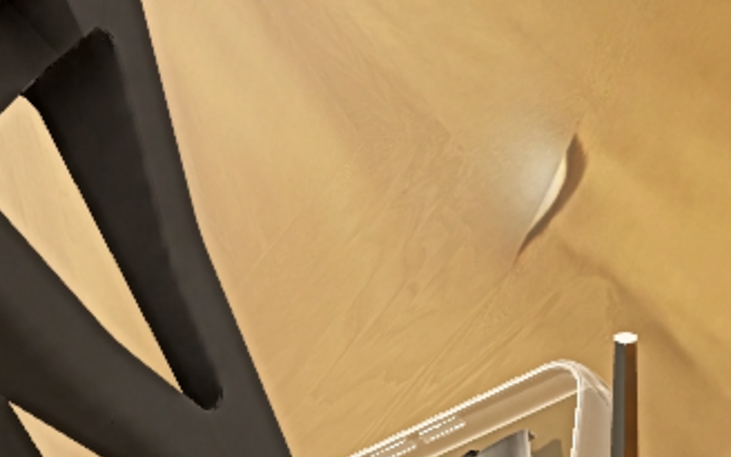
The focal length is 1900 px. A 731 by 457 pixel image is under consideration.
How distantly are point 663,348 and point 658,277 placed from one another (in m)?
0.021

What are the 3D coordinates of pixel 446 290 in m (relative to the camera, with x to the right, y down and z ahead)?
(0.020, 0.015, 0.460)

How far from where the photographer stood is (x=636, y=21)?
46.7 cm

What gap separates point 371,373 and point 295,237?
3.26 inches

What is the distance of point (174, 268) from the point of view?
0.797ft

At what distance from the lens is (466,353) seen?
0.437 meters

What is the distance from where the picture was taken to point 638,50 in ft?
1.504

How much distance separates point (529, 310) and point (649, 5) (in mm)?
90

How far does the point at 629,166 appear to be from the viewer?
43.2cm

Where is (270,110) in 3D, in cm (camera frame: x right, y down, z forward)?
(-3.0, -3.7, 60.2)

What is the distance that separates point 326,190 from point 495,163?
0.249 ft

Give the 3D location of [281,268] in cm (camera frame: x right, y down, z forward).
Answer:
(-2.3, 1.1, 53.2)

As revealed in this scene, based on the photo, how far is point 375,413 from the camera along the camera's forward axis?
452 mm

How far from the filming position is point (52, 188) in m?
0.706

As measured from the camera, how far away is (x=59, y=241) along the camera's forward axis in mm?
670

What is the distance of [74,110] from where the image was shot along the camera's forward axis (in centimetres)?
24.5
